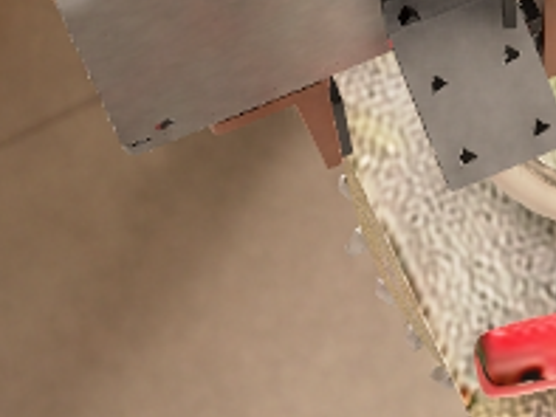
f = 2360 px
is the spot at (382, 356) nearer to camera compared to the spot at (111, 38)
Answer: No
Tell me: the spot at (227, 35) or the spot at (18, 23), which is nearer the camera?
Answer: The spot at (227, 35)
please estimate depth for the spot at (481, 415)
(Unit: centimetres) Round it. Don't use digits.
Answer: Sixty centimetres
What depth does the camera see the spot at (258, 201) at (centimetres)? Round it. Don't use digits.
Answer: One hundred forty-two centimetres
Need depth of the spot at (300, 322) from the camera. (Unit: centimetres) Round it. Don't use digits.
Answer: One hundred forty-one centimetres
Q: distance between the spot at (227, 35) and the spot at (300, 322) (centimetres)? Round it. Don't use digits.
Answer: Ninety-seven centimetres
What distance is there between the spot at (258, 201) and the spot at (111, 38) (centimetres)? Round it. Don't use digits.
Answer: Ninety-nine centimetres
